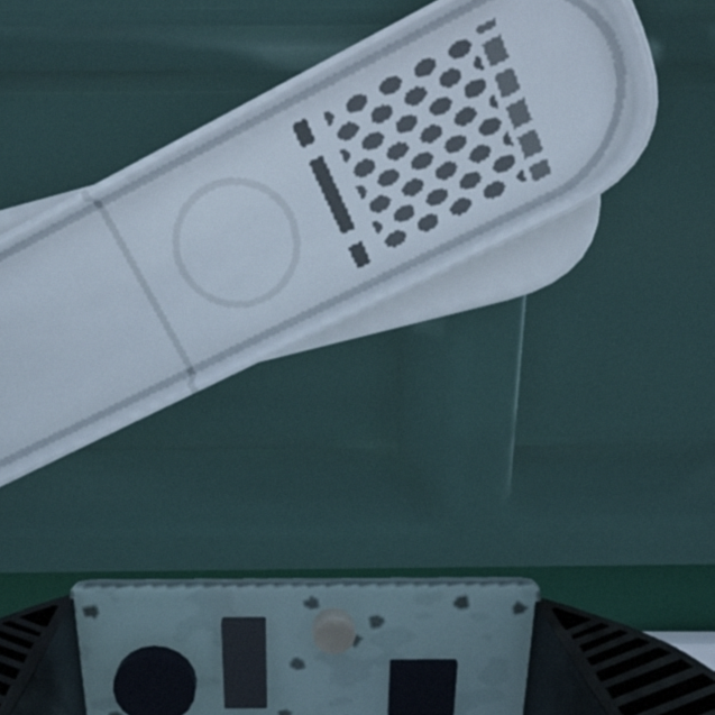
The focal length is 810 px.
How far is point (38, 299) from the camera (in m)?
0.136
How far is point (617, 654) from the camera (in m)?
0.103
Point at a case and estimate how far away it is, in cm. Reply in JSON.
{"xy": [277, 234], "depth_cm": 13.3}
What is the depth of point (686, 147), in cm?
15.8
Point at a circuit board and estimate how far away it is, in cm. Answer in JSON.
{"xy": [336, 665], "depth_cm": 11.6}
